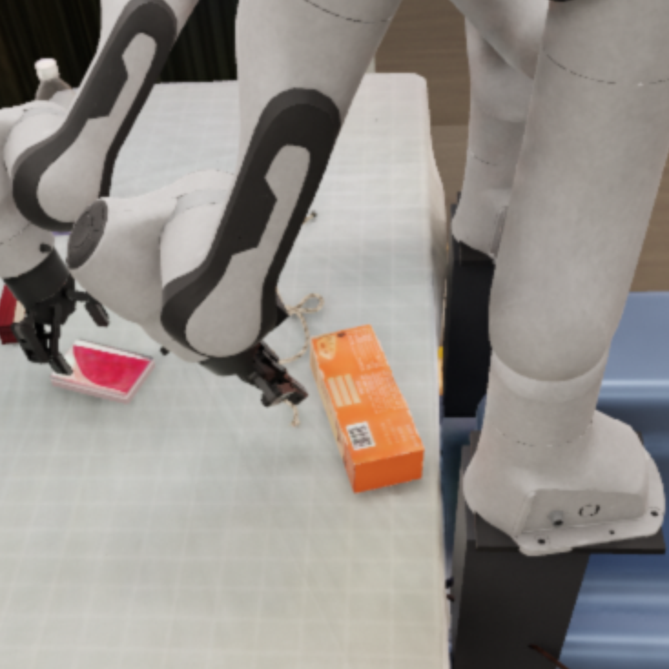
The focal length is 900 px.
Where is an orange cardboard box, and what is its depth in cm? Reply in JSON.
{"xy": [345, 370], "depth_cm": 113.3}
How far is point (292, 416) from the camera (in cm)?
116.3
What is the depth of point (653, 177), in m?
0.683
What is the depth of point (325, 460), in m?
1.112
